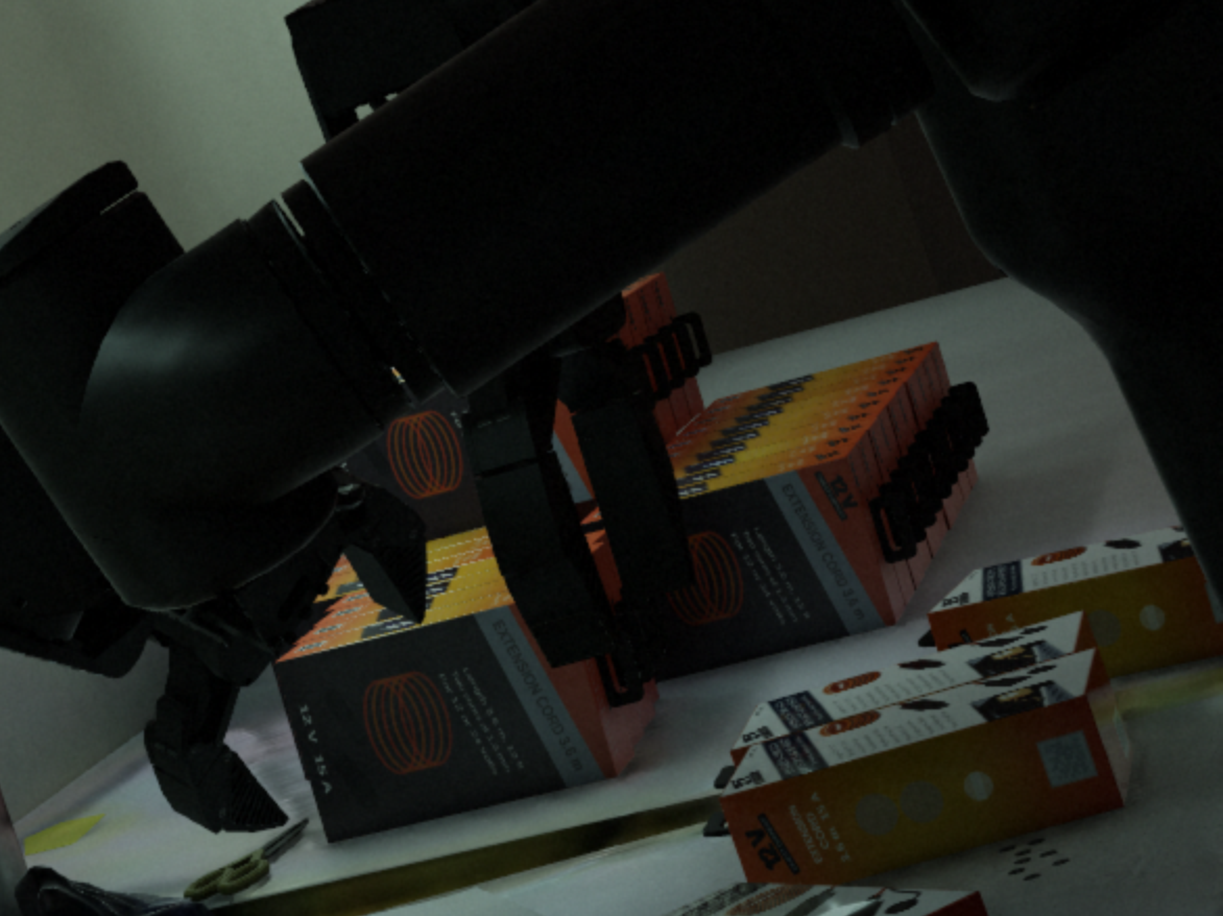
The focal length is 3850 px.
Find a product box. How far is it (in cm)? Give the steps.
Location: (1002, 735)
Opposite edges: (727, 836), (1122, 723)
Size in the image = √((1122 − 727)² + (836 − 723)²) = 411 px
Physical size ≈ 17.7 cm
Distance = focal length × physical size ÷ size in the image = 3850 × 17.7 ÷ 411 = 165.8 cm
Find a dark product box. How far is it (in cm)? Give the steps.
Location: (418, 752)
Opposite edges: (301, 749), (636, 665)
Size in the image = √((636 − 301)² + (749 − 665)²) = 345 px
Physical size ≈ 18.3 cm
Distance = focal length × physical size ÷ size in the image = 3850 × 18.3 ÷ 345 = 204.2 cm
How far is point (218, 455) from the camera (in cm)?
111.8
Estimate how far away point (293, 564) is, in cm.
151.7
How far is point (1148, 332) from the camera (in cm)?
126.9
